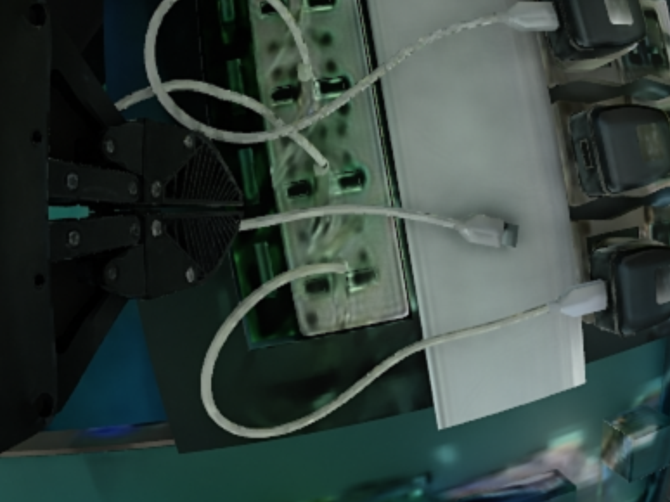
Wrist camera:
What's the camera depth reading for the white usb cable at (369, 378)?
0.224 meters
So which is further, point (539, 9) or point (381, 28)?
point (381, 28)
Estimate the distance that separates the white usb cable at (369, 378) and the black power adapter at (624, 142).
0.163 meters
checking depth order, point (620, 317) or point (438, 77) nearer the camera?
point (620, 317)
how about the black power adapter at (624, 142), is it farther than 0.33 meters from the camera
no
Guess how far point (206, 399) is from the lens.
0.182 meters
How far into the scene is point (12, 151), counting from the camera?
0.068 meters
